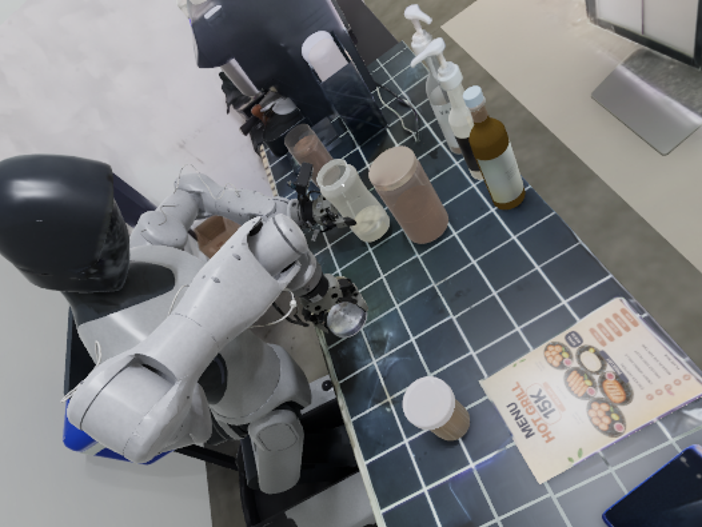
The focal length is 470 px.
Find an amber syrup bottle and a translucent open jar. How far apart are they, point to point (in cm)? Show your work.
Amber syrup bottle: pixel (505, 164), depth ≈ 94.0 cm
Translucent open jar: pixel (361, 203), depth ≈ 106.8 cm
Difference in the image plane ≈ 29.7 cm
Depth difference = 106.8 − 94.0 = 12.8 cm
Straight-line distance = √(difference in the image plane² + depth difference²) = √(29.7² + 12.8²) = 32.3 cm
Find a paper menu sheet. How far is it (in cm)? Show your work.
Location: (557, 400)
Edge pixels: (511, 434), (665, 342)
Size in pixels = √((665 − 511)² + (434 − 342)²) = 179 px
Actual size ≈ 29.9 cm
Distance from the camera = focal length × actual size / size in pixels = 470 × 29.9 / 179 = 78.5 cm
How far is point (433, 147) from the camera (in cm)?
125.7
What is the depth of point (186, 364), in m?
0.59
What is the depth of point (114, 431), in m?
0.54
